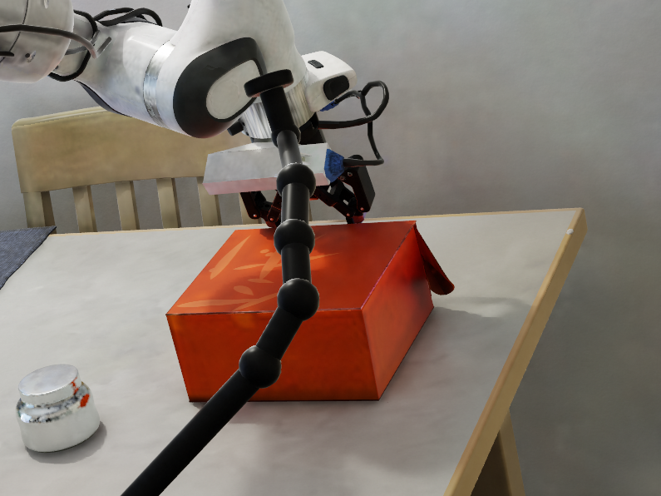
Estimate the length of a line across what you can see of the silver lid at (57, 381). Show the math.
Physical size ≈ 6.3 cm
Endpoints: (19, 394), (79, 374)
Apparent size = √((79 - 19)² + (394 - 374)²) = 63 px
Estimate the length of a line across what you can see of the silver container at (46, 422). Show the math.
Physical size ≈ 8.0 cm
Endpoints: (20, 430), (96, 409)
Apparent size = √((96 - 20)² + (430 - 409)²) = 79 px
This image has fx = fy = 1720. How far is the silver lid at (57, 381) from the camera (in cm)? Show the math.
Distance = focal length × physical size / apparent size = 1720 × 6.3 / 63 = 172.0 cm
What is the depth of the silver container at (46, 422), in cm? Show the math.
Distance = focal length × physical size / apparent size = 1720 × 8.0 / 79 = 174.2 cm
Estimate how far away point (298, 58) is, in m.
1.756
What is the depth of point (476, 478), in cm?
157.4
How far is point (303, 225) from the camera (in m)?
1.211
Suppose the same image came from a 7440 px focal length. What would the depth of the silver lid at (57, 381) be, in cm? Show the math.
Distance = focal length × physical size / apparent size = 7440 × 6.3 / 63 = 744.0 cm
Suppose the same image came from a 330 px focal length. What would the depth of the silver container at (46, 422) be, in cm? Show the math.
Distance = focal length × physical size / apparent size = 330 × 8.0 / 79 = 33.4 cm
